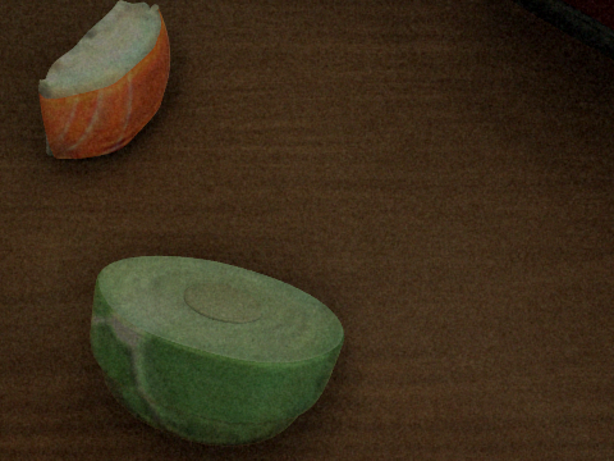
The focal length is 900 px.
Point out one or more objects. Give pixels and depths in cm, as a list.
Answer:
- halved green vegetable [238, 382]: 19.3 cm

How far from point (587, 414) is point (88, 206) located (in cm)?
15.4

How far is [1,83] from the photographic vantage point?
11.84 inches

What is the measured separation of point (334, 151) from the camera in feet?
0.972

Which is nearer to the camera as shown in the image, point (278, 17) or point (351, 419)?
point (351, 419)

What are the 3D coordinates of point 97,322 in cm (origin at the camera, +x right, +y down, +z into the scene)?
(-4.7, 2.1, 20.2)

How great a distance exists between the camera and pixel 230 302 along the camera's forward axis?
21.4 centimetres

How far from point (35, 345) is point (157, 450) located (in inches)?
1.78

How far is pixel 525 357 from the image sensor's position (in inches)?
9.95

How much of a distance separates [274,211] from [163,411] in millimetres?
92

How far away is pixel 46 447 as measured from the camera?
0.222 meters

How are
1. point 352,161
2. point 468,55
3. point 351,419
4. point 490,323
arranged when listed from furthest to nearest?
point 468,55
point 352,161
point 490,323
point 351,419

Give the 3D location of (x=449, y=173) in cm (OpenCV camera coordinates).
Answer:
(4.6, -1.9, 29.5)

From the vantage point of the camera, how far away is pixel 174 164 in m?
0.285

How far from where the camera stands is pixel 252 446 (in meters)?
0.227

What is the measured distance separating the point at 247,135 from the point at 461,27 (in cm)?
10.3

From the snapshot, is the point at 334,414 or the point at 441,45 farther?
the point at 441,45

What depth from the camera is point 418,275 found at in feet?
0.877
